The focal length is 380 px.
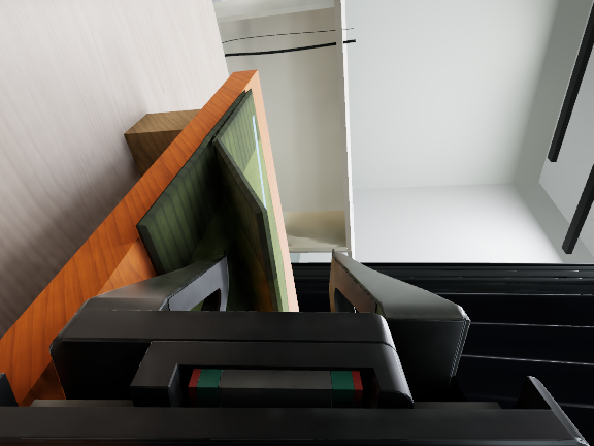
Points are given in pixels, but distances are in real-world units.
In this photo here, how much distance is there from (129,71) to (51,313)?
0.23 metres

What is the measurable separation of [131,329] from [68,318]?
0.04 metres

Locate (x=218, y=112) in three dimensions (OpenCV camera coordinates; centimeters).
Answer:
(-4.7, -6.6, 22.6)

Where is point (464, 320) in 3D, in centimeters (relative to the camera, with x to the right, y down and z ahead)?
(3.6, 2.1, 8.3)

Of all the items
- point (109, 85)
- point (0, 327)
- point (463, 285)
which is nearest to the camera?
point (0, 327)

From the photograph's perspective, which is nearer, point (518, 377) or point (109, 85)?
point (109, 85)

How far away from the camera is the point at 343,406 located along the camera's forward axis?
0.07 metres

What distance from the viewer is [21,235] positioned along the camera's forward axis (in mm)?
189

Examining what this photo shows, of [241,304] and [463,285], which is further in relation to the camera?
[463,285]

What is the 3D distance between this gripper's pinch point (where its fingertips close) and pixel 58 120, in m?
0.16

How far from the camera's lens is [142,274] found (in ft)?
0.43

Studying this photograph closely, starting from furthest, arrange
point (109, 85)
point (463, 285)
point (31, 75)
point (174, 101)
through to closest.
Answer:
point (463, 285) > point (174, 101) > point (109, 85) > point (31, 75)

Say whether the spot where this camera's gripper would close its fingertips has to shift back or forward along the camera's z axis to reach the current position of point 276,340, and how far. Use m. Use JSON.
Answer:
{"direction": "back", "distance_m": 0.087}

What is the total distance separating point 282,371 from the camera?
0.218 feet

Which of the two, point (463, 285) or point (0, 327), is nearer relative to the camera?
point (0, 327)

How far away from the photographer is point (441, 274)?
1.62 metres

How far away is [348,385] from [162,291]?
2.04 inches

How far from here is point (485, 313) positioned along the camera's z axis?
1848 millimetres

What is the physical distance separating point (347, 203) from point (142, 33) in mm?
1623

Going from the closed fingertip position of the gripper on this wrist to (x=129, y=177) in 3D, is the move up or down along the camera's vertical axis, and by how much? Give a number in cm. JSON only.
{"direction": "up", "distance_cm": 5.2}

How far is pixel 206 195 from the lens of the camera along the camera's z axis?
7.04 inches

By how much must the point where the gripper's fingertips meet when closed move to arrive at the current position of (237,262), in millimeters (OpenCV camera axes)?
(-27, 5, 62)

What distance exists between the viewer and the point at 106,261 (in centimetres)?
12.1

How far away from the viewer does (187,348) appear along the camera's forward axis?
0.07m

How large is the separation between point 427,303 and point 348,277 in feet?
0.11

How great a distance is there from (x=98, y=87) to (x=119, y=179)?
2.45 inches

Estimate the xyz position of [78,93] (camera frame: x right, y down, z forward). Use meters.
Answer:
(-0.135, -0.080, 0.231)
